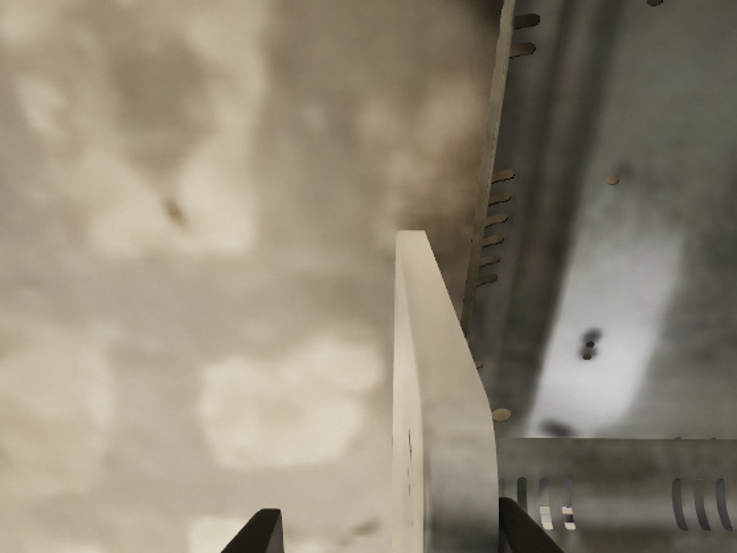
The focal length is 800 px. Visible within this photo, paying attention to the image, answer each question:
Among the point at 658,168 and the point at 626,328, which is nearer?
the point at 658,168

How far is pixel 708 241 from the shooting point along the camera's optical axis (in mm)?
273

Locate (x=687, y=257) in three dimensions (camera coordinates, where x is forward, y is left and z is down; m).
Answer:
(0.277, -0.111, -0.007)

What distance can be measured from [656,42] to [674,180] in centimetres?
4.7

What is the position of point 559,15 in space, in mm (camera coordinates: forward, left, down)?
(230, -54, -74)

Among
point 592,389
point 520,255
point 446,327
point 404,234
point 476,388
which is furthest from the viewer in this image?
point 592,389

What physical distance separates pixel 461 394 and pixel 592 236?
0.181 m

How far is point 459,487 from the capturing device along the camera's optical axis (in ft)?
0.311

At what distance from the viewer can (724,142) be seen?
0.827ft

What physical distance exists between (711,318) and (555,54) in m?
0.121

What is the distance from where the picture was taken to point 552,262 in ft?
0.918

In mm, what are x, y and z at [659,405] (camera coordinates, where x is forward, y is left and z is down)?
(319, -118, 52)

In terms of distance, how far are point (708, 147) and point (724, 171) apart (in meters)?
0.011

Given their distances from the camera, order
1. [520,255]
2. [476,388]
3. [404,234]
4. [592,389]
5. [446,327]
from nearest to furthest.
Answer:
1. [476,388]
2. [446,327]
3. [404,234]
4. [520,255]
5. [592,389]

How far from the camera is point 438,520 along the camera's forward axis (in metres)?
0.094

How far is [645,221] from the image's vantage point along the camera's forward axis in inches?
10.60

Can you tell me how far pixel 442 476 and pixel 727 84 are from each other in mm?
194

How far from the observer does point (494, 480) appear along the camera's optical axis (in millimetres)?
95

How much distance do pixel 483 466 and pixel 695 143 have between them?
0.191m

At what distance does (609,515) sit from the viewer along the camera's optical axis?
0.946ft

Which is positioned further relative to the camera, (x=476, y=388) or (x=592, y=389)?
(x=592, y=389)

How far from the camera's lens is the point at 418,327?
14.1 cm

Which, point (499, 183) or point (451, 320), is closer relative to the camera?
point (451, 320)
